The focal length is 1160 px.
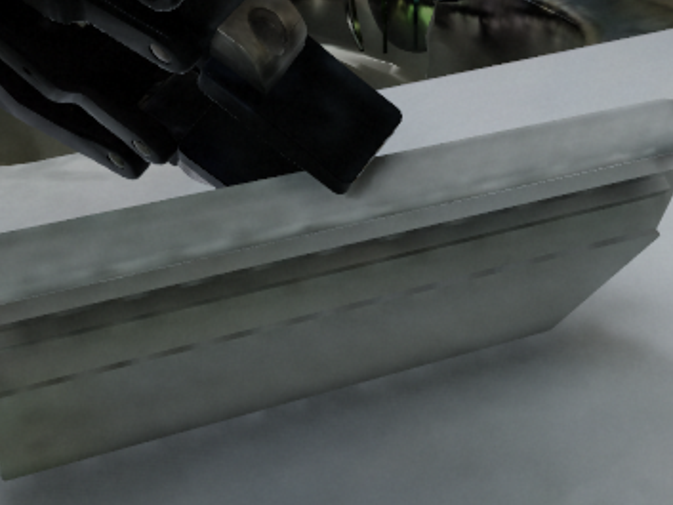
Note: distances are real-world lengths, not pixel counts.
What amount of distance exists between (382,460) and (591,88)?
0.270 m

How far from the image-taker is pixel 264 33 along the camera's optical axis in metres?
0.225

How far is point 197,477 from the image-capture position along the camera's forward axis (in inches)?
11.73

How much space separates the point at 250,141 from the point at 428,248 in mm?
54

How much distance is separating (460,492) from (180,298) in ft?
0.331

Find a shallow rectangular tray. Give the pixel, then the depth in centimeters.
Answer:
(313, 265), 23.4 centimeters

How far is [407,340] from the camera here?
0.294 m

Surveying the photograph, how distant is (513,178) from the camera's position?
24.6cm

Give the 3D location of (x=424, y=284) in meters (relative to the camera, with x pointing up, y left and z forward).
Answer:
(-0.007, -0.020, 0.258)

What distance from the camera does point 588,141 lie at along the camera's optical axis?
0.251 m

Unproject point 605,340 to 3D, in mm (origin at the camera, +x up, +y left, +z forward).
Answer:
(-26, -81, 342)

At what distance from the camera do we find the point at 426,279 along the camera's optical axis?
0.256 m

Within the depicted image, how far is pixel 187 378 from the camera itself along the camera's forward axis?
261 mm

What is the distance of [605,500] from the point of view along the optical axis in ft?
0.926
